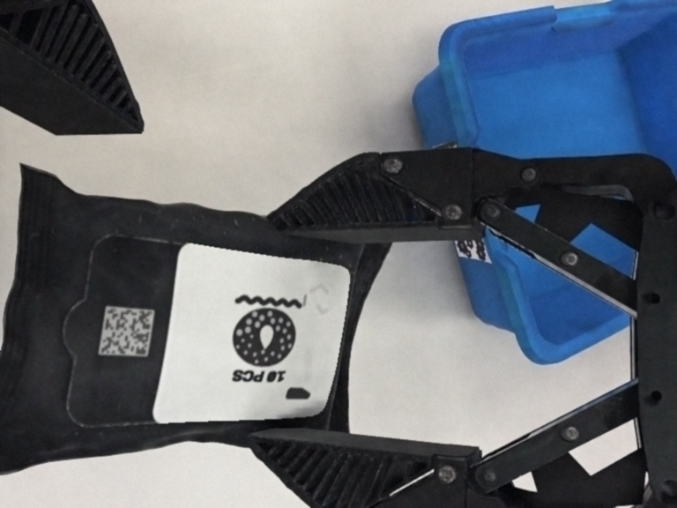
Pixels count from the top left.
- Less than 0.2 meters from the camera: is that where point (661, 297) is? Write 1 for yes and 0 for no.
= 1
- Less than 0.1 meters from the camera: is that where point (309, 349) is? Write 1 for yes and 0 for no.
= 0
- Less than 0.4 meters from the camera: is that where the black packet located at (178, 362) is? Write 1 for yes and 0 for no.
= 1
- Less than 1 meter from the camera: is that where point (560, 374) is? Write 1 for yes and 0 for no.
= 1
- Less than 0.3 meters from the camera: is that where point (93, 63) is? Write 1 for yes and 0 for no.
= 1
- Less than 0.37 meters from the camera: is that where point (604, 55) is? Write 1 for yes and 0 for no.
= 0
